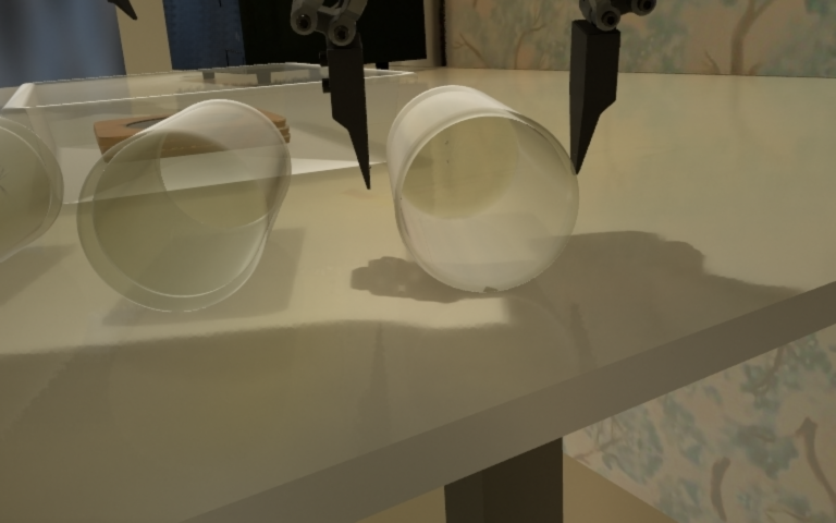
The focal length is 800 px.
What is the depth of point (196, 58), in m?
1.597
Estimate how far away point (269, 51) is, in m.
1.382
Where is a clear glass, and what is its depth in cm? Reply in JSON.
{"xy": [506, 174], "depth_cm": 37.7}
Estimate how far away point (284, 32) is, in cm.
138.7
